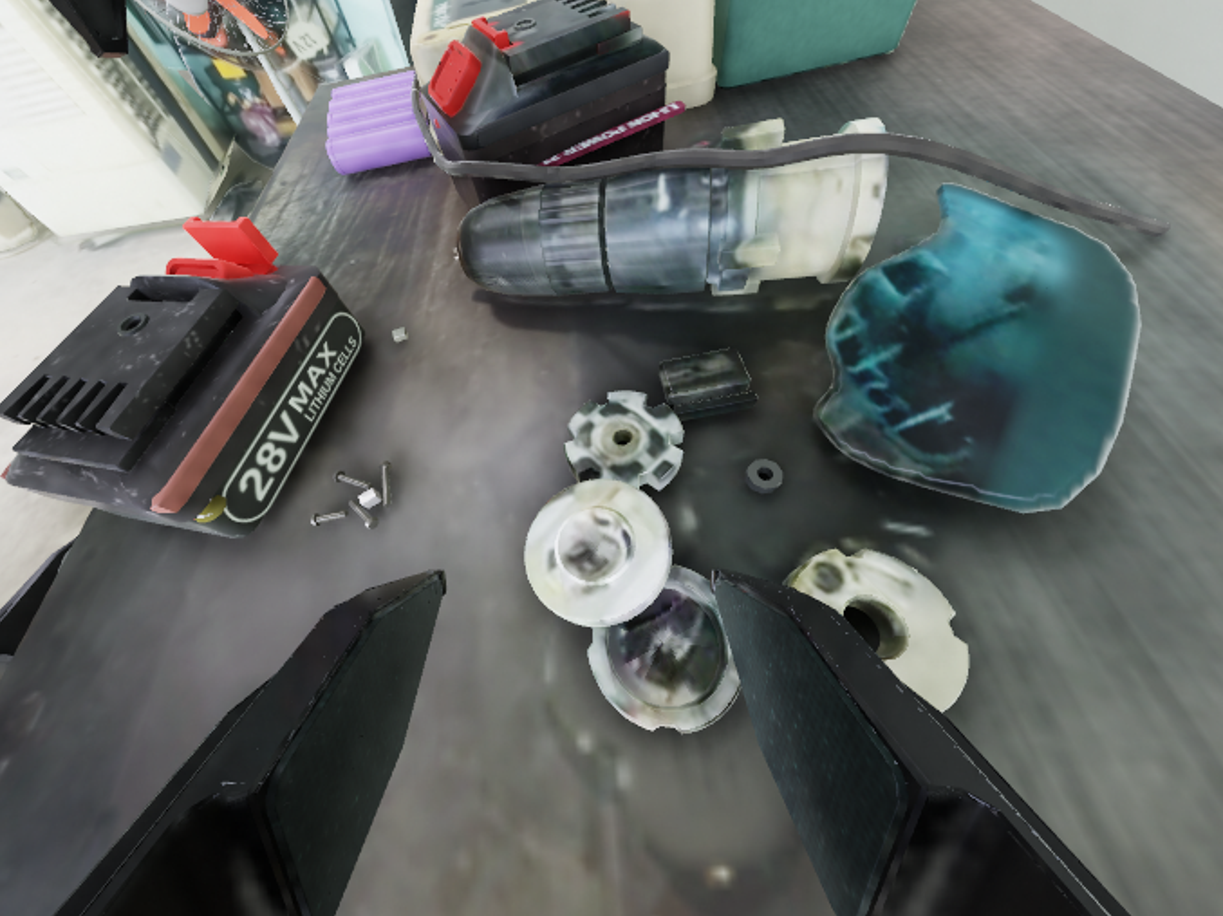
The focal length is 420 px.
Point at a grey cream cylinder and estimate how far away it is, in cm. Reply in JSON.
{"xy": [808, 232], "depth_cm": 14.0}
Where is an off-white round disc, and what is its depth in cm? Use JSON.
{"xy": [591, 541], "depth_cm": 12.8}
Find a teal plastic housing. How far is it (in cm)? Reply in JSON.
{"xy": [922, 383], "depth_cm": 12.6}
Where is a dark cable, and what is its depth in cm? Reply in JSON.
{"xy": [952, 156], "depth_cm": 12.4}
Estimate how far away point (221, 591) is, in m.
0.147
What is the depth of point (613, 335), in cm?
18.0
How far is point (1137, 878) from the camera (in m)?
0.087
